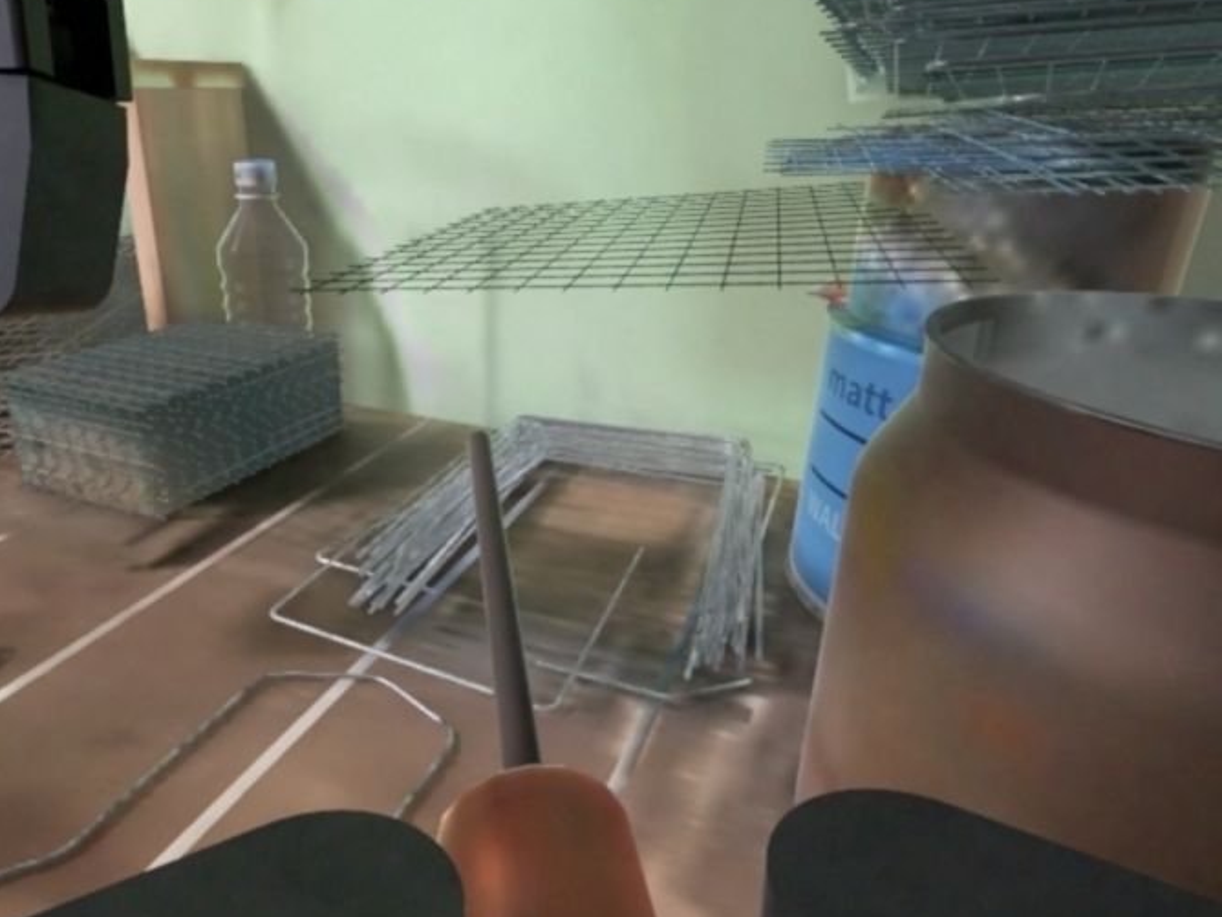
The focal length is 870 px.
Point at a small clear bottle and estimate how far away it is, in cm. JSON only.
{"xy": [249, 275], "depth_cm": 47.0}
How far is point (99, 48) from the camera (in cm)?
21.7
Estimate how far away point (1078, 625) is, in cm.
13.4
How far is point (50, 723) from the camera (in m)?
0.26
